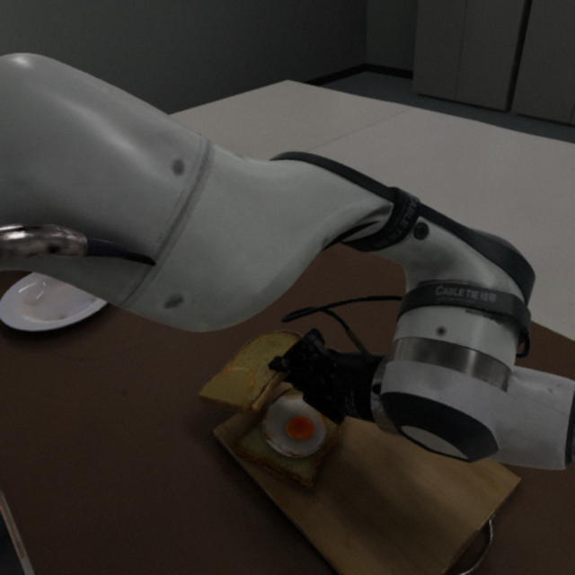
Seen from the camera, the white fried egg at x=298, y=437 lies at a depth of 25.0 inches.
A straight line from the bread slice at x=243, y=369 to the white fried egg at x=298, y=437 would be 4.6 inches long.
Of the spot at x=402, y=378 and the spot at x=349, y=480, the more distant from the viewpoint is the spot at x=349, y=480.
